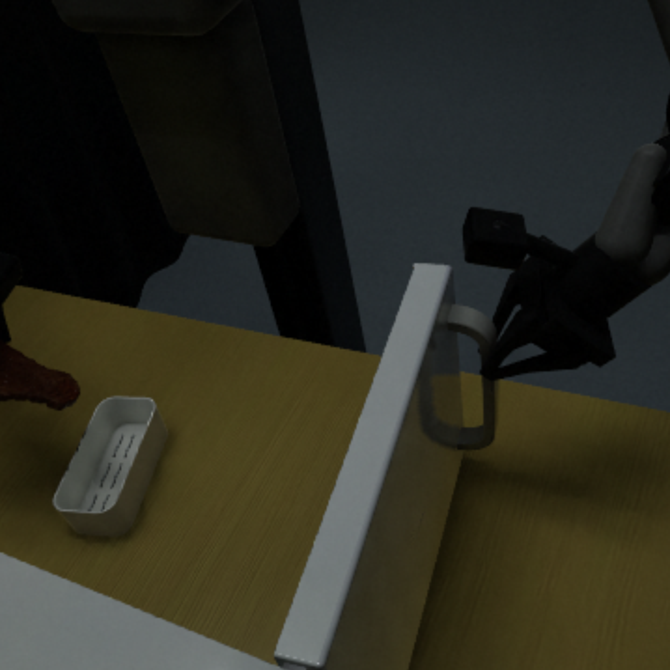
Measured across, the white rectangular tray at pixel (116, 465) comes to nine centimetres.
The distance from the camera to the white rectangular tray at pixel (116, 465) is ninety centimetres.
